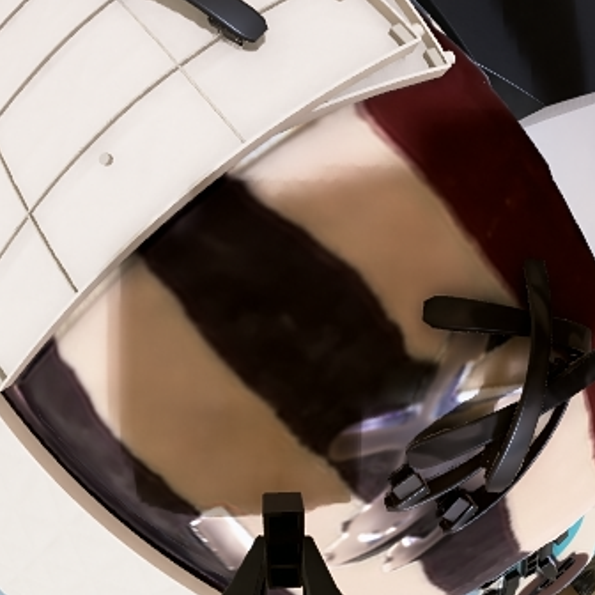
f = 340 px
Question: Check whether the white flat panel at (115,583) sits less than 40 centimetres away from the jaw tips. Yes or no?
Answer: yes

